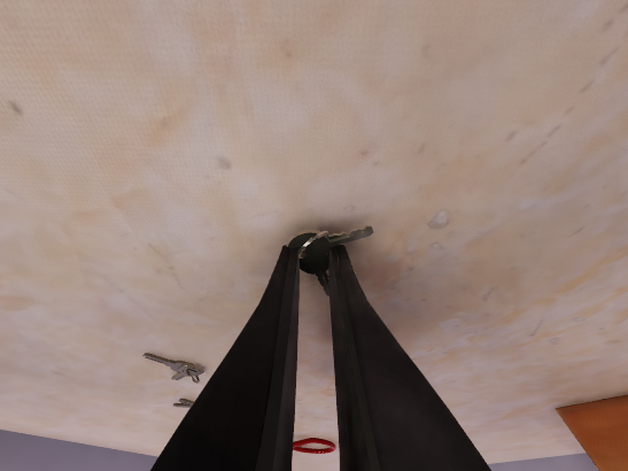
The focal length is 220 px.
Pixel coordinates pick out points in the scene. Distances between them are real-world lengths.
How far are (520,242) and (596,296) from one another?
2.86 inches

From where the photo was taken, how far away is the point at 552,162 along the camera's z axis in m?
0.082

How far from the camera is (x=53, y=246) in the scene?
10.1cm

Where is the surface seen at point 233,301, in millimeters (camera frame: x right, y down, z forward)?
(-48, 38, 129)

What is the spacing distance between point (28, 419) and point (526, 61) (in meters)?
0.541

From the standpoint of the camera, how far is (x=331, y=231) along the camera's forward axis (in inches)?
3.89

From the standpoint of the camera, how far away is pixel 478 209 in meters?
0.093

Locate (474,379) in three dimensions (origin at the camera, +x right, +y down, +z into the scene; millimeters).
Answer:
(135, 121, 196)

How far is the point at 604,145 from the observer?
7.8 cm

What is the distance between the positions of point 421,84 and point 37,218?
0.524 ft

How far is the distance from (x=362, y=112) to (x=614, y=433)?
35.0cm

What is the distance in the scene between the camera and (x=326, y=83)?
6.5 cm

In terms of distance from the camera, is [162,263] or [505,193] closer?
[505,193]

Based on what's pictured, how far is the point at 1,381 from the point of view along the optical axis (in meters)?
0.198

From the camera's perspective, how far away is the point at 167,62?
0.061 m

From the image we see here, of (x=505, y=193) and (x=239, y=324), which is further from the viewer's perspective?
(x=239, y=324)
